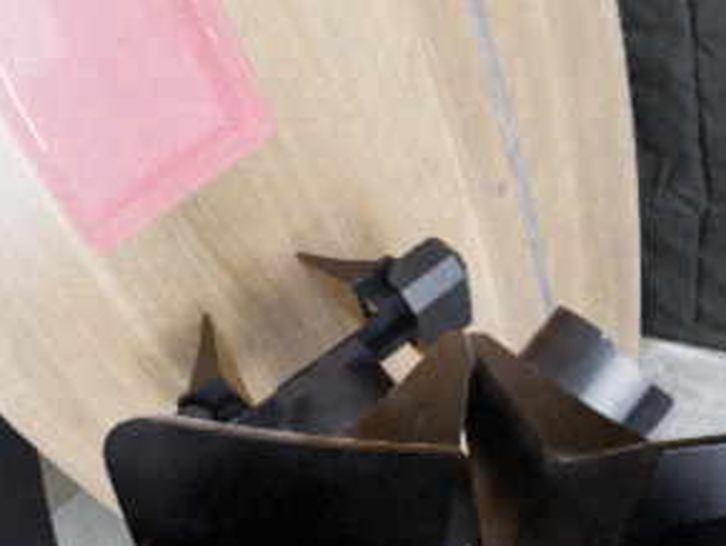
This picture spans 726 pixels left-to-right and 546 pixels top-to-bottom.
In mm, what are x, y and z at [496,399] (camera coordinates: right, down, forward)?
(20, 20, 75)

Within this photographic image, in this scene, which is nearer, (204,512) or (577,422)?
(204,512)

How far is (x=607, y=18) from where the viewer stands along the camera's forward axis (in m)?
0.51

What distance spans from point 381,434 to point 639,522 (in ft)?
0.11

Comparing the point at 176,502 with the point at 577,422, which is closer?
the point at 176,502

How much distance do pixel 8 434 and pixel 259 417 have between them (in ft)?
2.29

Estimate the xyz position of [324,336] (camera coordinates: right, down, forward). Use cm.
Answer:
(-3.1, 5.0, 39.9)

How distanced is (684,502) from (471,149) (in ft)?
1.40

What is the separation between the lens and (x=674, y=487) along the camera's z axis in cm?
3.3

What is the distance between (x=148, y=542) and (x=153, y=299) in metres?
0.29

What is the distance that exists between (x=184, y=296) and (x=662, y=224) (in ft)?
2.60

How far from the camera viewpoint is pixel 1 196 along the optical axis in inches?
9.02

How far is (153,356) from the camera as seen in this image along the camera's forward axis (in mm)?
316

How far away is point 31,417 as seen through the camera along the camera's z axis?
10.76 inches

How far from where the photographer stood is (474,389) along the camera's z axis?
89 millimetres

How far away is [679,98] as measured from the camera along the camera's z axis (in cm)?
61.3

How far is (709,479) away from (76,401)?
0.34 m

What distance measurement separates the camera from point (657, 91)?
63.0 cm

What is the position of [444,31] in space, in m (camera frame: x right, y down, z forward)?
(0.064, -0.193, 0.373)

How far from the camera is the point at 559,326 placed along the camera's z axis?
0.595 ft
